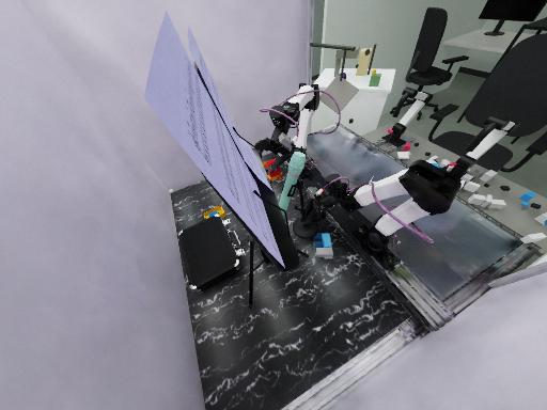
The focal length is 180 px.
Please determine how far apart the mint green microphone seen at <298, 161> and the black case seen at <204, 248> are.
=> 56.0 cm
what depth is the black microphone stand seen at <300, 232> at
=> 80.2 cm
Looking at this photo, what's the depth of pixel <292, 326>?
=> 64.2 cm
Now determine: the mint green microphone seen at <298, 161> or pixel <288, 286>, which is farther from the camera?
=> pixel <288, 286>
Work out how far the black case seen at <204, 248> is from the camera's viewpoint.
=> 80.0 cm
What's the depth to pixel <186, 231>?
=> 86.8 cm
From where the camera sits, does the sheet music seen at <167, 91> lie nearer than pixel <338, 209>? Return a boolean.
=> true
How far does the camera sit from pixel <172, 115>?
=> 9.6 cm
